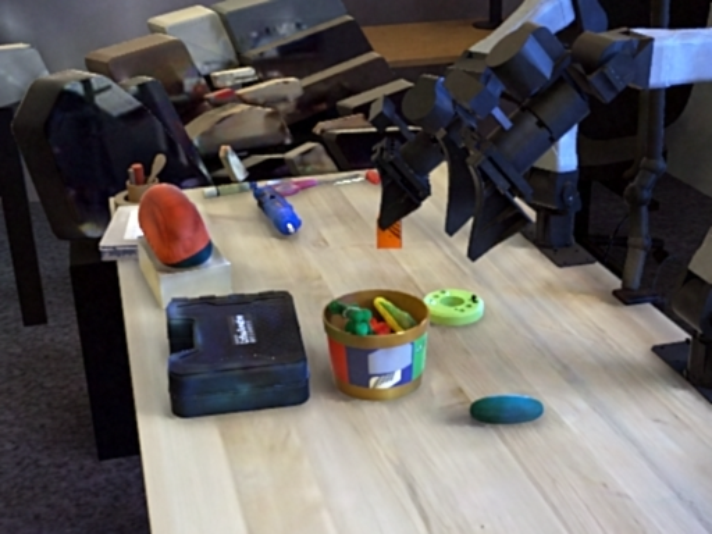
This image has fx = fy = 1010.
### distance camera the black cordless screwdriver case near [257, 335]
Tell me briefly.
Looking through the camera, the black cordless screwdriver case near [257, 335] is about 1.33 metres away.

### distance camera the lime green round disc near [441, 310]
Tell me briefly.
Looking through the camera, the lime green round disc near [441, 310] is about 1.47 metres away.

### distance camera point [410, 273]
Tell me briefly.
Looking through the camera, point [410, 273] is about 1.65 metres away.

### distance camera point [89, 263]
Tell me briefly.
Looking through the camera, point [89, 263] is about 2.47 metres away.

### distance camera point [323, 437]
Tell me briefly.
Looking through the camera, point [323, 437] is about 1.21 metres away.

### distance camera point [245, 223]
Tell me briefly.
Looking through the camera, point [245, 223] is about 1.88 metres away.

